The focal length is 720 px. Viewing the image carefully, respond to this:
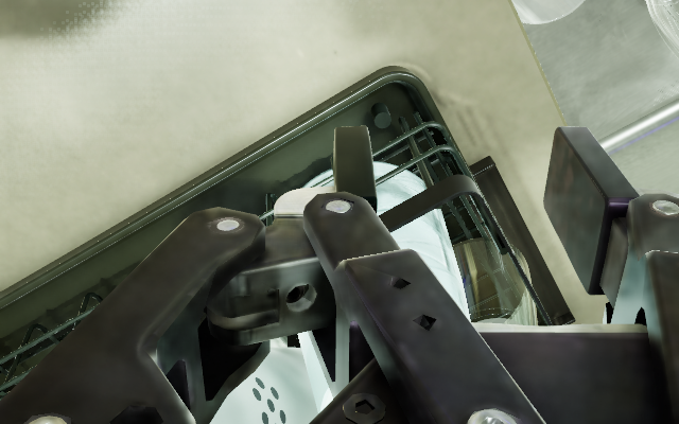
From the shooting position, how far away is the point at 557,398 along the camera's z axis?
0.088 m

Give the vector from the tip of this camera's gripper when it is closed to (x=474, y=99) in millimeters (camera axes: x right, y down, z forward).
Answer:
(46, -49, 218)

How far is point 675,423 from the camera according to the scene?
7.6 centimetres

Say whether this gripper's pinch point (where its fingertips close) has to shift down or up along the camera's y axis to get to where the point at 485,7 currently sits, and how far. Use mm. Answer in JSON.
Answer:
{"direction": "up", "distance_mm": 91}

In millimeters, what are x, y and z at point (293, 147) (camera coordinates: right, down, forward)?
(-25, -35, 389)

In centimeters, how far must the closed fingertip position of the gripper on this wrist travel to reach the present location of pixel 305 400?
18.6

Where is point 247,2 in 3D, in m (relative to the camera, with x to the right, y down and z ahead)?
(-0.045, -0.102, 0.353)

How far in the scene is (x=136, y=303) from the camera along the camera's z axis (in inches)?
3.90

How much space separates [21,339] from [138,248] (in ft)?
0.324

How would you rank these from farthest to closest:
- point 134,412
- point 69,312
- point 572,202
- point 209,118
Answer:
point 69,312 → point 209,118 → point 572,202 → point 134,412

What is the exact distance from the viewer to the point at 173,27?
0.356 m

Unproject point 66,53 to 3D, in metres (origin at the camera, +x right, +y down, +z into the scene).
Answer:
(-0.135, -0.078, 0.357)

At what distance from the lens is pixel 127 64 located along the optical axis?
363 millimetres

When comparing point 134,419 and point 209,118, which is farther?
point 209,118

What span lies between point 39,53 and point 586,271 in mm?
304

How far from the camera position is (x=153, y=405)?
8.3cm

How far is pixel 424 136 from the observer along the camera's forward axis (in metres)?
0.378

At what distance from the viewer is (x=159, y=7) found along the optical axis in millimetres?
350

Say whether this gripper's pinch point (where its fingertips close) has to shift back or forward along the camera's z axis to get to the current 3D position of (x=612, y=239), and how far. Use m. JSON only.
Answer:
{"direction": "back", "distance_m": 0.038}

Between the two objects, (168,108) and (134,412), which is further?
(168,108)

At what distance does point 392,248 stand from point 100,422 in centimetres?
4.9

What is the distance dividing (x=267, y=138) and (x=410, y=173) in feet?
0.254

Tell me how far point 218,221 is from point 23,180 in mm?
310

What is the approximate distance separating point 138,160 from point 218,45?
78 millimetres

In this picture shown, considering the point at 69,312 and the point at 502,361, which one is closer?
the point at 502,361

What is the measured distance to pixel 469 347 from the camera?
0.277 feet

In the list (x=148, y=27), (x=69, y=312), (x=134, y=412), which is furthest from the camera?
(x=69, y=312)
